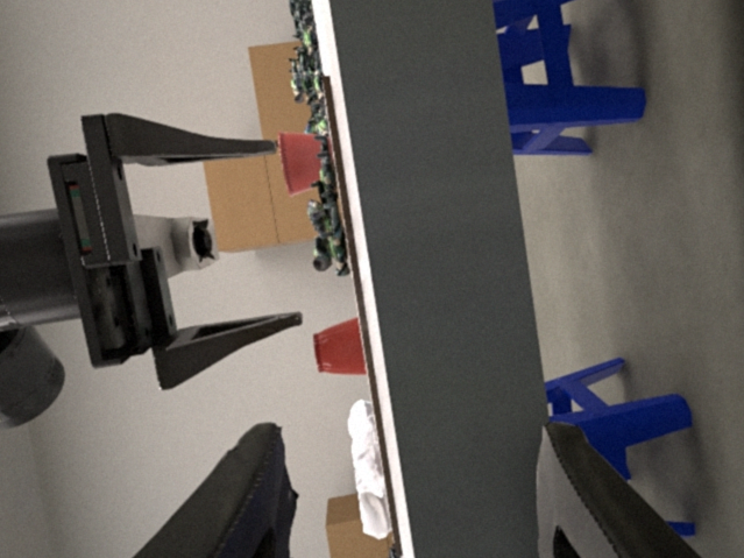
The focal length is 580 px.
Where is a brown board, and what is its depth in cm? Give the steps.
Location: (354, 253)
Edges: (325, 75), (399, 556)
Size in pixels = sqrt((399 - 325)^2 + (556 - 75)^2) = 487 px
Real size: about 16.6 cm
Depth = focal length * real size / size in pixels = 580 * 16.6 / 487 = 19.8 cm
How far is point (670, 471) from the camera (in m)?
1.501
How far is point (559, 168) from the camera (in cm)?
192.3
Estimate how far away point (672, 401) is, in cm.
137.3
